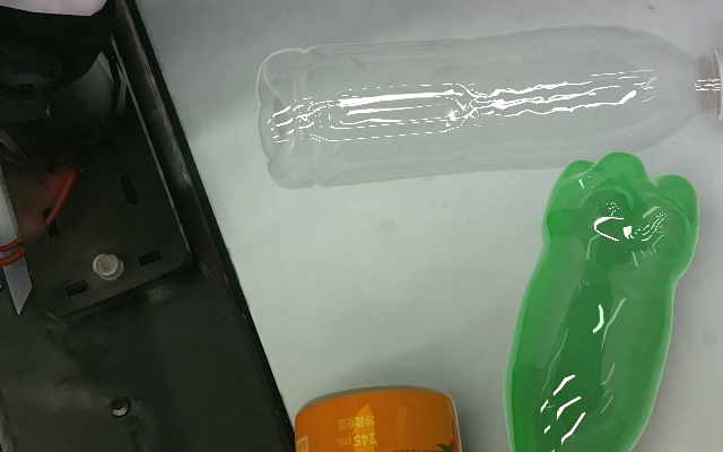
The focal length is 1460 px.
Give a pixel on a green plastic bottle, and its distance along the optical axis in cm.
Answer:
(624, 318), 55.9 cm

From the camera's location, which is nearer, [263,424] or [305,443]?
[305,443]

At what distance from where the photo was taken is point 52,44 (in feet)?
1.822

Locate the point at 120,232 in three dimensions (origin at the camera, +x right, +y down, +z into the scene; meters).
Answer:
(-0.107, 0.003, 0.647)

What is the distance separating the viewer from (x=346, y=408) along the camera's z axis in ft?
1.823

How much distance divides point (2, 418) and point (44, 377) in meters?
0.025

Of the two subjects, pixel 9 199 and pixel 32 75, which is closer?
pixel 32 75

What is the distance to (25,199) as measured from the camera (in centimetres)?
66.0

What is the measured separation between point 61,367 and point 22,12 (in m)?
0.183

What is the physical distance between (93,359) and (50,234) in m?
0.060

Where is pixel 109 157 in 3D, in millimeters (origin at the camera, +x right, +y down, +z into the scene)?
(-114, -31, 660)

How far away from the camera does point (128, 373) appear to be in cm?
64.3

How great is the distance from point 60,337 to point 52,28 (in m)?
0.167

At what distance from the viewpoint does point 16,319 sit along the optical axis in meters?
0.660

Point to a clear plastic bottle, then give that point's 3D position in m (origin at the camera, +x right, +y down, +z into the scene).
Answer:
(377,137), at (0.007, -0.037, 0.608)

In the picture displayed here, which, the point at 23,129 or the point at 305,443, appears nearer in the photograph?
the point at 305,443

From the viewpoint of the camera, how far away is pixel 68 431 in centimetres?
63.8

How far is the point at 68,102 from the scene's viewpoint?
2.042ft

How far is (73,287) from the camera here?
64.5 cm
